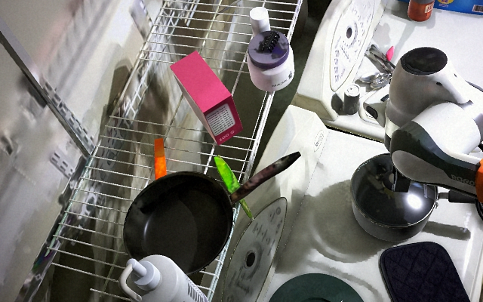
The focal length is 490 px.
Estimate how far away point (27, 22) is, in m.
0.834
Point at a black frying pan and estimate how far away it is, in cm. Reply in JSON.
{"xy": [201, 204], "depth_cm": 95.9}
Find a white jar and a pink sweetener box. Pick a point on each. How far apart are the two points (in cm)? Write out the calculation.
White jar: at (278, 75), depth ≈ 102.0 cm
Pink sweetener box: at (196, 92), depth ≈ 93.5 cm
Difference across the image ≈ 16.8 cm
Depth difference = 102.0 − 93.5 = 8.5 cm
Straight-line distance = √(difference across the image² + depth difference²) = √(16.8² + 8.5²) = 18.8 cm
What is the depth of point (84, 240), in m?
1.114
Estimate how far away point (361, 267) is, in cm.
115.3
